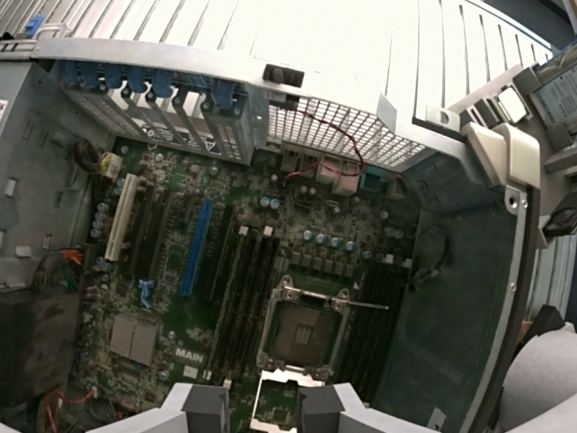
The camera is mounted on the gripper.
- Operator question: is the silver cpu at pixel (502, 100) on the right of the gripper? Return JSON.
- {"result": true}
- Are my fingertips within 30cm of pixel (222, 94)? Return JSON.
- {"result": true}
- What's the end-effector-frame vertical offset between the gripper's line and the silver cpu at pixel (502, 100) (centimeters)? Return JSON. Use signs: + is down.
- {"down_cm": -21.3}
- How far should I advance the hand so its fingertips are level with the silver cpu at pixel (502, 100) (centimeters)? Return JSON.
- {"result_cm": 20.6}
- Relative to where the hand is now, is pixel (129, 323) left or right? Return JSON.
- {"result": "left"}
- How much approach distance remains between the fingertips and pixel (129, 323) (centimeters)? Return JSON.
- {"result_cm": 19.0}
